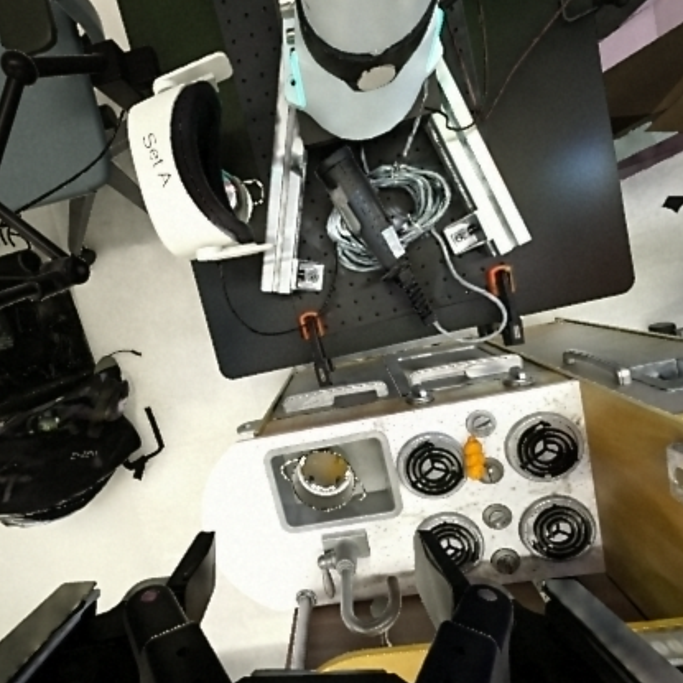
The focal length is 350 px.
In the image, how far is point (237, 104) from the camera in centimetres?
47.3

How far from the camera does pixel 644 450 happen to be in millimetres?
567

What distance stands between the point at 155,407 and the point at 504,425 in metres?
1.176

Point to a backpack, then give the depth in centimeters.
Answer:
(48, 487), 94.7 centimeters

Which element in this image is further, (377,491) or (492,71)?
(377,491)

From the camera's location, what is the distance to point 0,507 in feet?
2.870

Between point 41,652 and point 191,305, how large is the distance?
49.85 inches

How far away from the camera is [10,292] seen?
0.306 m

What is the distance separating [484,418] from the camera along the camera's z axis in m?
0.685

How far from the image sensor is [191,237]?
361 millimetres

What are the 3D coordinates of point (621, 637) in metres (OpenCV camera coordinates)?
(0.059, 0.064, 0.086)

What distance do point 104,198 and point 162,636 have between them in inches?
57.85

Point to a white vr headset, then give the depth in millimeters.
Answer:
(185,107), 336 millimeters

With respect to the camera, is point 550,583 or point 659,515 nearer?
point 550,583

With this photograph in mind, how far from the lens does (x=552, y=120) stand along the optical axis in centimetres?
48.3

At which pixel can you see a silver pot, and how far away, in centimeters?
(328,489), 79.2 centimeters

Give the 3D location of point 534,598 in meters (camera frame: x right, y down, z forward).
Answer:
(0.347, 0.475, 0.719)

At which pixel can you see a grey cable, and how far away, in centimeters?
(380,175), 45.7 centimeters

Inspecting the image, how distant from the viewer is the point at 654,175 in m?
1.164

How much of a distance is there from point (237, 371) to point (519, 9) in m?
0.611

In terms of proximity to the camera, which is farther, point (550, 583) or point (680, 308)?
point (680, 308)
